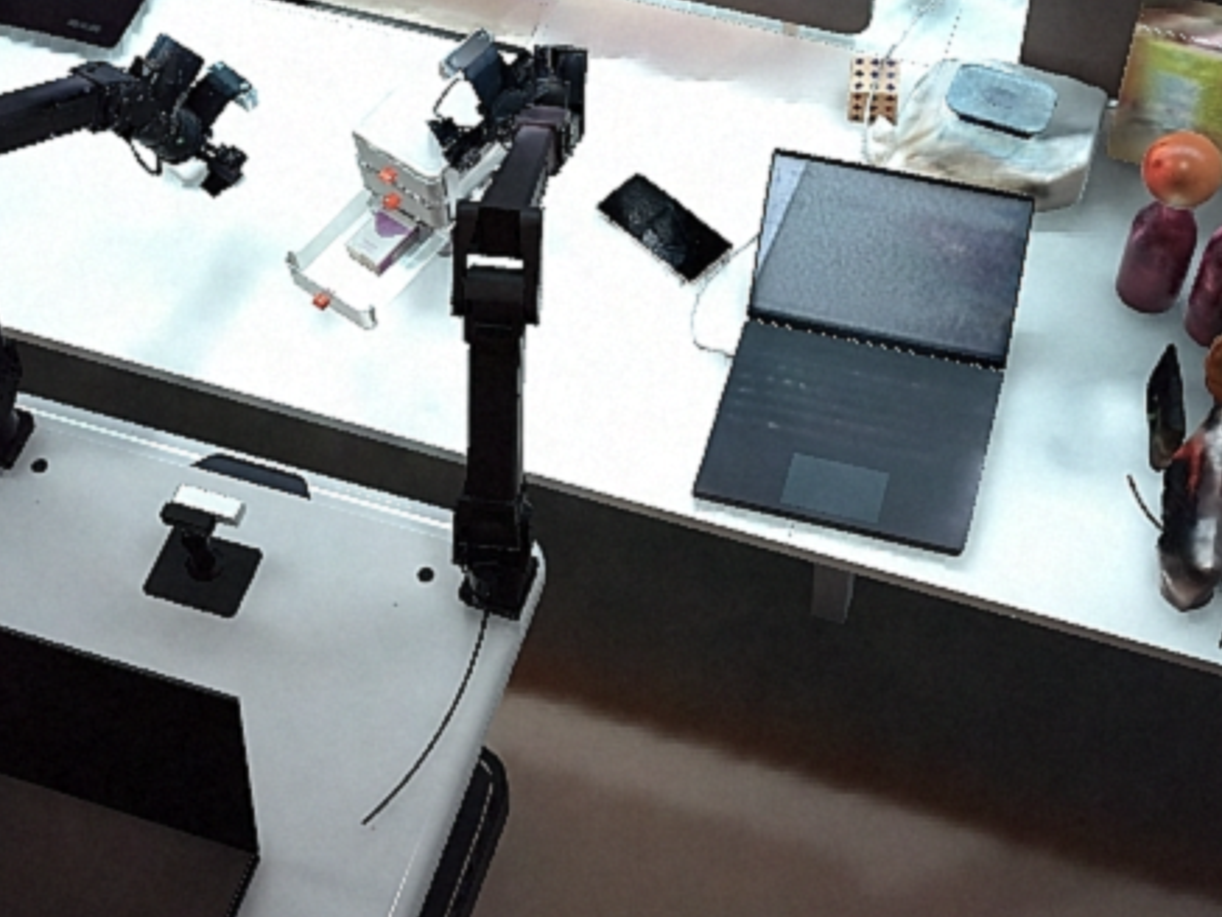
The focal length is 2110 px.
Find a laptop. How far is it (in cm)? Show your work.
Location: (904, 479)
Edges: (826, 527), (906, 173)
Apparent size = sqrt((906 - 826)^2 + (527 - 173)^2) = 363 px
Real size: about 41.2 cm
Depth = focal length * real size / apparent size = 2110 * 41.2 / 363 = 239.5 cm
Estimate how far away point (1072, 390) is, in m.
2.390
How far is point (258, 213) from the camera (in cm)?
257.8
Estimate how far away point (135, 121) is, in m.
2.309
